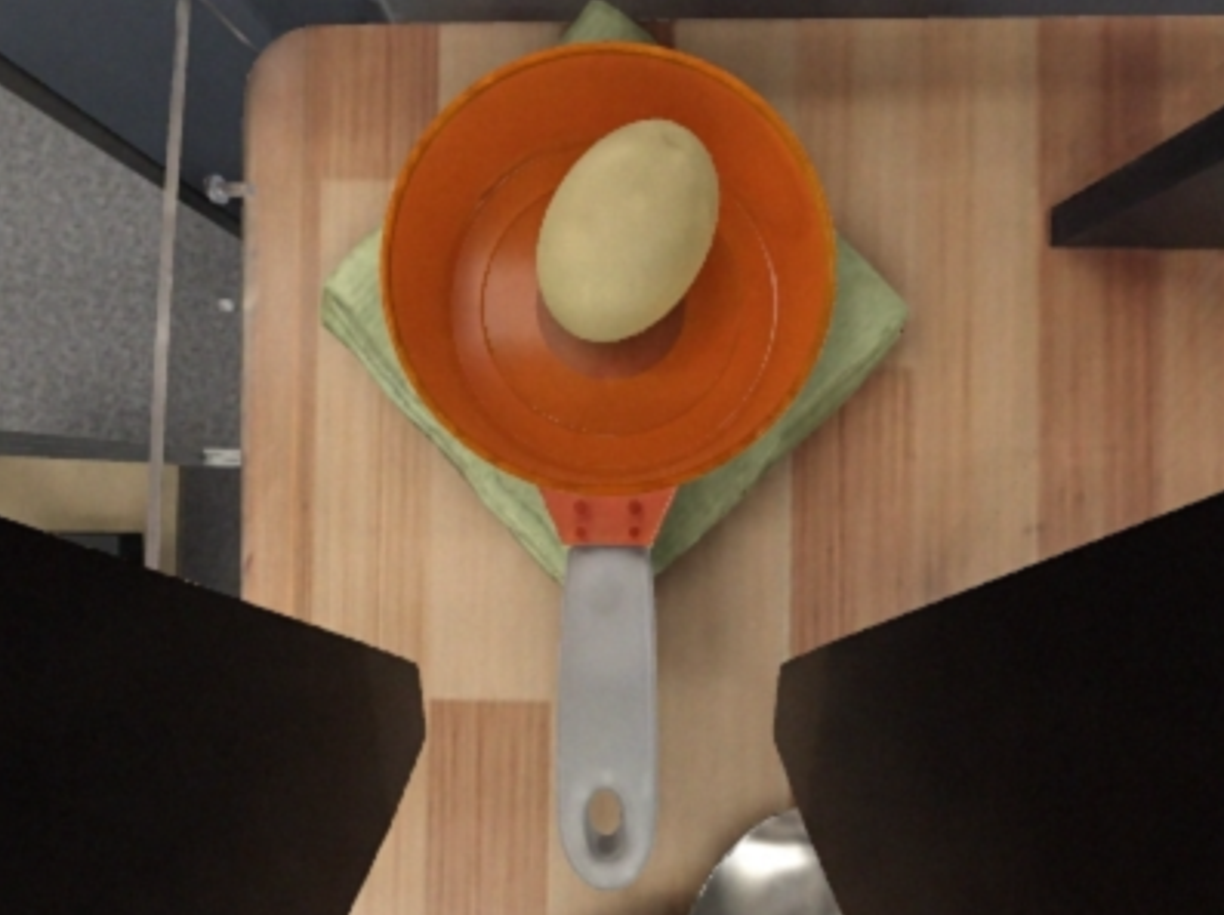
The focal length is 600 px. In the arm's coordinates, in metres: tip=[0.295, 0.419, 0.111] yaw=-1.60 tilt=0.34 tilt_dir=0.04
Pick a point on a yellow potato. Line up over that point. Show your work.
Yellow potato: at (624, 217)
Going straight down, the gripper lands at: (607, 631)
Error right in the image ≈ 0.003 m
Error up in the image ≈ 0.077 m
Image right, in the arm's axes = (cos(yaw), sin(yaw)) = (cos(-1.60), sin(-1.60)) = (-0.029, -1.000)
Image up, in the arm's axes = (-sin(yaw), cos(yaw)) = (1.000, -0.029)
Move = error right × image right + error up × image up = 0.003 × (-0.029, -1.000) + 0.077 × (1.000, -0.029) = (0.077, -0.005) m
New position = tip + move = (0.295, 0.419) + (0.077, -0.005) = (0.372, 0.414) m
Length of the move = √(0.077² + (-0.005)²) = 0.077 m
Lined up already (within 0.02 m)? 0.077 ≥ 0.02, so no
